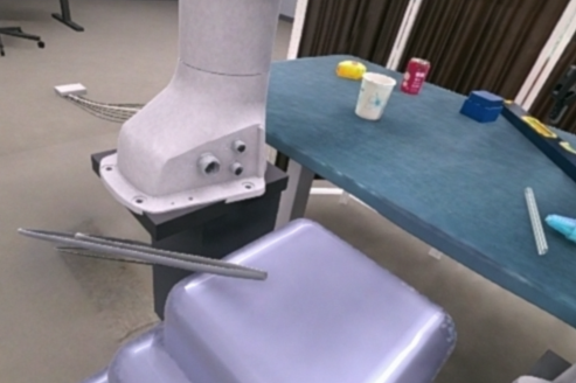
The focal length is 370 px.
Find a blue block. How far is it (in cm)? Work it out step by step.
Location: (472, 106)
Edges: (468, 99), (498, 114)
Size in pixels = sqrt((498 - 468)**2 + (114 - 99)**2) = 34 px
True size ~ 8.0 cm
Depth = focal length * true size / size in pixels = 370 * 8.0 / 34 = 87.1 cm
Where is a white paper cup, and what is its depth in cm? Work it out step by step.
Location: (373, 98)
Edges: (371, 118), (380, 74)
Size in pixels = sqrt((380 - 371)**2 + (118 - 74)**2) = 45 px
True size ~ 10.1 cm
Depth = focal length * true size / size in pixels = 370 * 10.1 / 45 = 83.0 cm
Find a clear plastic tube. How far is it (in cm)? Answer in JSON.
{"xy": [540, 235], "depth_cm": 50.0}
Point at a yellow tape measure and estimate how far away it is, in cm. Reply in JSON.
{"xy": [342, 68], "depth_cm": 102.2}
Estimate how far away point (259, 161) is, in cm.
47.3
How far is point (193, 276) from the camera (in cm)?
33.7
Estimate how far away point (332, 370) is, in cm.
27.5
